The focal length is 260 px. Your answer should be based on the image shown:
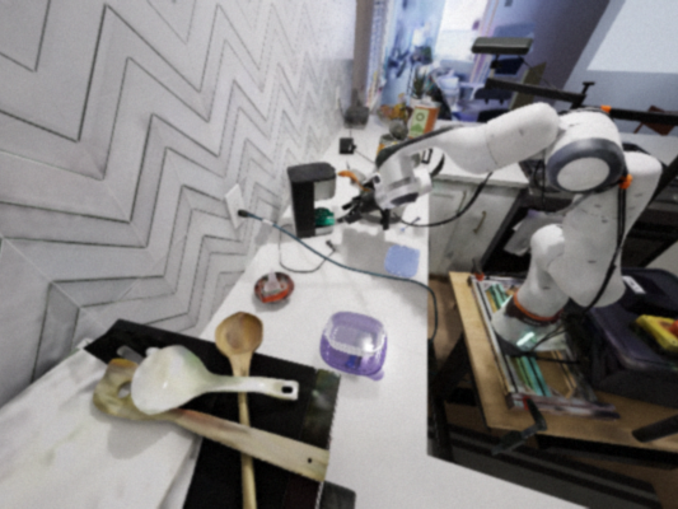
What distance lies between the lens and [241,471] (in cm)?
28.2

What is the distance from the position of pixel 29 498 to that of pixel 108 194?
396 millimetres

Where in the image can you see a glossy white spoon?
(153, 379)

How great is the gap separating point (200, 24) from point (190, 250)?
49.4 centimetres

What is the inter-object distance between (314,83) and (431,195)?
90.3 centimetres

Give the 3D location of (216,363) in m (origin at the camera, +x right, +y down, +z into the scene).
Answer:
(-0.175, 0.154, 0.363)

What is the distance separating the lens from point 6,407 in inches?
11.43

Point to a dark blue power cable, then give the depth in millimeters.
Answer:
(263, 236), 873 millimeters

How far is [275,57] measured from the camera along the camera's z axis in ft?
2.848

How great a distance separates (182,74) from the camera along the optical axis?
20.50 inches

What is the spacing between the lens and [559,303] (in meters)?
0.795

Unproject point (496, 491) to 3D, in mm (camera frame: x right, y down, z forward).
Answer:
(308, 468, 541)

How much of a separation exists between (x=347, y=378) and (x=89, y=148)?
2.290ft

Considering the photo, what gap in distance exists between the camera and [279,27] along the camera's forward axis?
85.6 cm

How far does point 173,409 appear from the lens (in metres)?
0.294

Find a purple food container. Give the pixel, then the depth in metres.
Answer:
[346,360], 0.666 metres

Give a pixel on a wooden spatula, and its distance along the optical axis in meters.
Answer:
(271, 446), 0.277 meters

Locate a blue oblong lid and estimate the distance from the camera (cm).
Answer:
(408, 262), 98.8 cm

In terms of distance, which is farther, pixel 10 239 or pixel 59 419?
pixel 10 239

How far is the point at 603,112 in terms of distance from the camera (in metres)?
0.564

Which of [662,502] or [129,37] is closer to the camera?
[129,37]

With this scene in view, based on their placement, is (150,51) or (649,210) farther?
(649,210)
